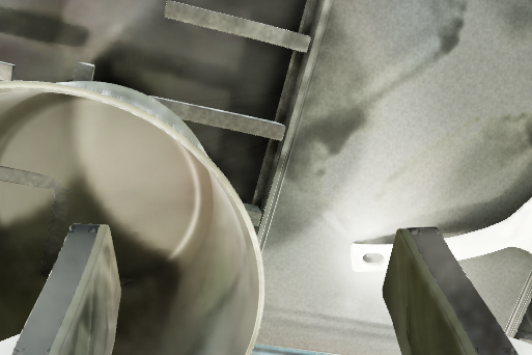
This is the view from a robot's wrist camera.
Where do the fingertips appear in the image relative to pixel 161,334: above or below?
above
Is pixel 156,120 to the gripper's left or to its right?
left
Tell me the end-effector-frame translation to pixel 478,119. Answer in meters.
right by 0.167m, then down by 0.070m, then forward by 0.196m
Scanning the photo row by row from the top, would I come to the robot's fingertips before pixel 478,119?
no
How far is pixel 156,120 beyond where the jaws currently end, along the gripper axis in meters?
~0.064m
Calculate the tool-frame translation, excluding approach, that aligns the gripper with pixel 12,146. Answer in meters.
left by 0.136m, then down by 0.065m
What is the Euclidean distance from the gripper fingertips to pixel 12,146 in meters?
~0.213m
